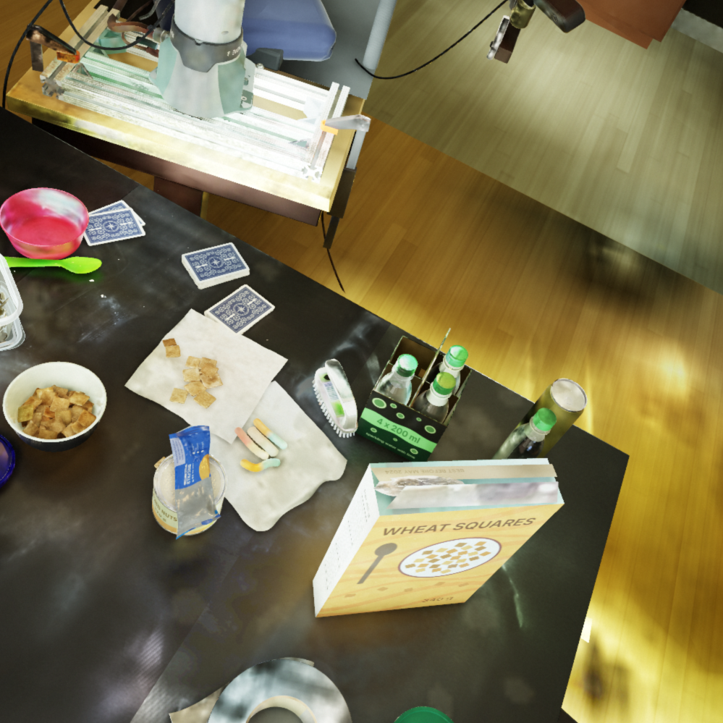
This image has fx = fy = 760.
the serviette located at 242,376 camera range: 43.2 inches
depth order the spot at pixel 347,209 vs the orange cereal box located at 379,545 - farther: the spot at pixel 347,209
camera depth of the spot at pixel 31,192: 45.4 inches
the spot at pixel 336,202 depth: 61.8 inches
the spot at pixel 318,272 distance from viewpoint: 89.8 inches
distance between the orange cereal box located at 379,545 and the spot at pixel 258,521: 10.2 inches
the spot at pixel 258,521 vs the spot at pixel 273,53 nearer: the spot at pixel 258,521
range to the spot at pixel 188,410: 41.1 inches
